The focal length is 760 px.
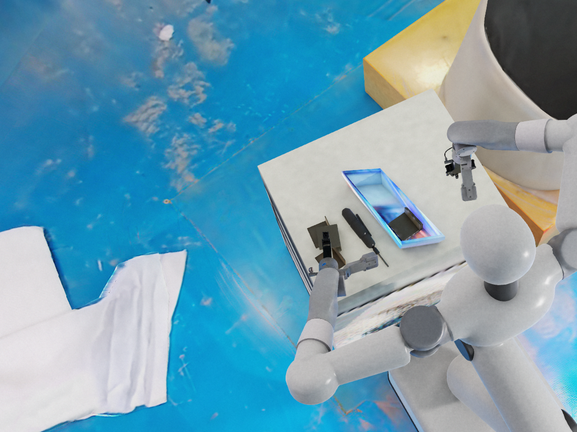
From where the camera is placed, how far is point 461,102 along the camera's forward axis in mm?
3015

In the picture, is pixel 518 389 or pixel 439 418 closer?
pixel 518 389

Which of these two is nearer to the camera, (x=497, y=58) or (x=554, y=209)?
(x=497, y=58)

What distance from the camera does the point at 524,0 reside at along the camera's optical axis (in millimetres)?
2700

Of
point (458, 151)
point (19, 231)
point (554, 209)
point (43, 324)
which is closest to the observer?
point (458, 151)

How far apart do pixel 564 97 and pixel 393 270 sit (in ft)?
2.84

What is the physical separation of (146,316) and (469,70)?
169.5cm

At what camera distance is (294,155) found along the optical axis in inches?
104.64

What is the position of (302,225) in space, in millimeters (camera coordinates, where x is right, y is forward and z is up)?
(48, 2545, -31)

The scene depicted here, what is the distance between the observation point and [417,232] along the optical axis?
247.4cm

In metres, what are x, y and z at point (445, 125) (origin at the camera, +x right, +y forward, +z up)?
(0.541, 2.628, 0.312)

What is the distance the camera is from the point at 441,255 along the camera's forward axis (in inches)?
96.70

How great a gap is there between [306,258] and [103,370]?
1.23 m

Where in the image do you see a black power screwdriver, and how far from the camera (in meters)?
[358, 226], 2.481 meters

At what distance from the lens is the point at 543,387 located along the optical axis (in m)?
2.18

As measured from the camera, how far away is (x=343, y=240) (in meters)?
2.50

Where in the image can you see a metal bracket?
[404, 222]

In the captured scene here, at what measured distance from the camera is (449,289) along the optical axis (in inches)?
75.38

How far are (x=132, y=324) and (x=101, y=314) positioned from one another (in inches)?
5.69

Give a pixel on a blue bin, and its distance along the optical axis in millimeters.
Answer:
(387,198), 2543 millimeters
